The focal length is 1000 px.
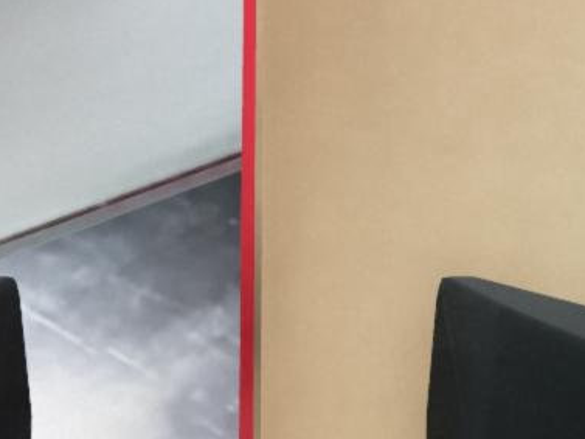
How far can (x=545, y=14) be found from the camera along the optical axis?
119 mm

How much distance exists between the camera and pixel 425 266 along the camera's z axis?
0.112 metres

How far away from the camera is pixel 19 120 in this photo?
1.334 ft

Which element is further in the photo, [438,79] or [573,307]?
[438,79]

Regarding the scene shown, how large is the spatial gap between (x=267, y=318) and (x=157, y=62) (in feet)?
1.048

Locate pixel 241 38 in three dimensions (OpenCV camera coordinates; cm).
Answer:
(-2.1, -7.6, 41.9)

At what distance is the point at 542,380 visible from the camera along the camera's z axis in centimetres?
4.8

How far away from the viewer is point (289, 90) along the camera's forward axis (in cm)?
11.5

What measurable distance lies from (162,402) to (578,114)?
46.6cm

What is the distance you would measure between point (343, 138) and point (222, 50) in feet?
1.022

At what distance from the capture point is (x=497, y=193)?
0.114 meters

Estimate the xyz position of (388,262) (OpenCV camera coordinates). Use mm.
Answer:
(11, 5, 112)

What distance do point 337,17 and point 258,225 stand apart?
0.166 ft

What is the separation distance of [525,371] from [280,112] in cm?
6.7

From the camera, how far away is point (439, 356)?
0.235ft

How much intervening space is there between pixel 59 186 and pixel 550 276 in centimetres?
31.5

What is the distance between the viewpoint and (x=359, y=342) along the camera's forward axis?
0.359 ft

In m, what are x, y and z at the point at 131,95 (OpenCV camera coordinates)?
(-0.067, -0.051, 0.411)

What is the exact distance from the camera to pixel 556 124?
0.383ft
